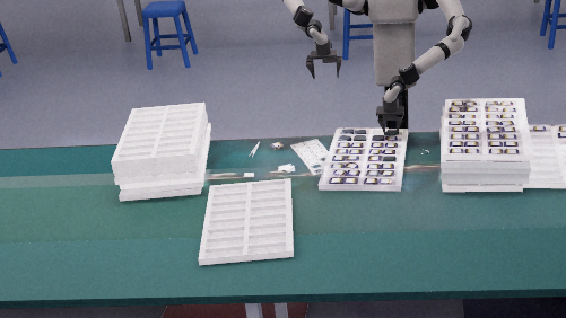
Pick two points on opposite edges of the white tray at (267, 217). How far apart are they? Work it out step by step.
Real size ≈ 28.5 cm
Opposite edges: (203, 225), (292, 217)
Size in pixels = √((292 − 203)² + (225 − 217)²) = 89 px
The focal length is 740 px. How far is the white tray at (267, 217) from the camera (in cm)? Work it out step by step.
Distance from the camera = focal length × real size ÷ size in pixels = 740 × 28.5 ÷ 89 = 237.0 cm
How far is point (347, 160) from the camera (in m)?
2.676
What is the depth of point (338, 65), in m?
2.792
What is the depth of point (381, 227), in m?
2.319
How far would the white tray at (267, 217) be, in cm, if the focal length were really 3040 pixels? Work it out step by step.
Distance from the camera = focal length × real size ÷ size in pixels = 3040 × 28.5 ÷ 89 = 973.5 cm
